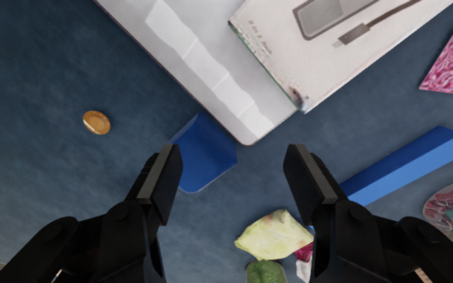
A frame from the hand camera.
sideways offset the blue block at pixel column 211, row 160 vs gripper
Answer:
1.8cm left
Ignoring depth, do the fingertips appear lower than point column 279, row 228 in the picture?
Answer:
no
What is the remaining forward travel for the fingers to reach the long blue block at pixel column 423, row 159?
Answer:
~6.8cm
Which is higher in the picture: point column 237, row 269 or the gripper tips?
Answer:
the gripper tips
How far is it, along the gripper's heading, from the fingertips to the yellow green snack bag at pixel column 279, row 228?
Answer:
~4.0cm
